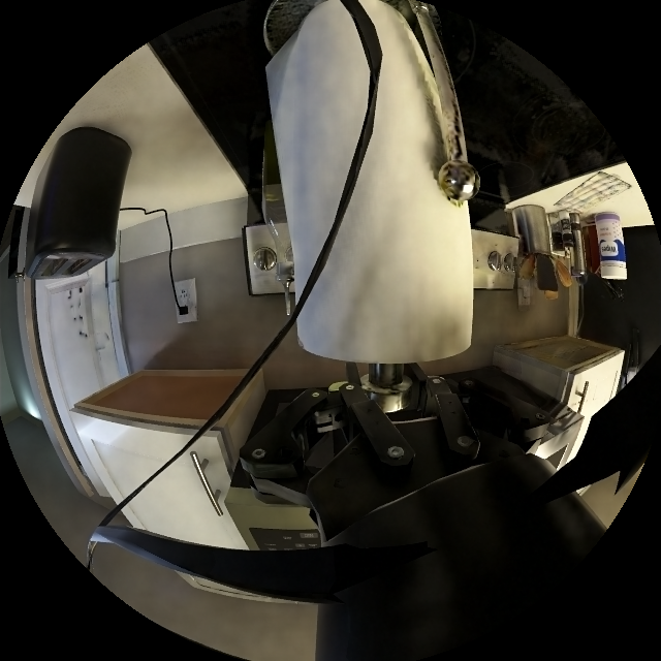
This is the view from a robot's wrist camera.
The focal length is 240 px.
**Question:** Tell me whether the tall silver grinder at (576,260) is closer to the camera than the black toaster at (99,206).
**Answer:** no

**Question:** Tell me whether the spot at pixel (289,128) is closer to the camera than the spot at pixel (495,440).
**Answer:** no

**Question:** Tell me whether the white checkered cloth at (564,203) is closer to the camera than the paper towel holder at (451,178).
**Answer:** no

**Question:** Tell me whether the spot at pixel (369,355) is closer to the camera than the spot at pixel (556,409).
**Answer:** yes

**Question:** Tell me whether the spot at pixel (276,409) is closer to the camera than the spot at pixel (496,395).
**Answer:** no

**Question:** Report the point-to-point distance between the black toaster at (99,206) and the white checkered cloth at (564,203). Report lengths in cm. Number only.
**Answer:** 105.2

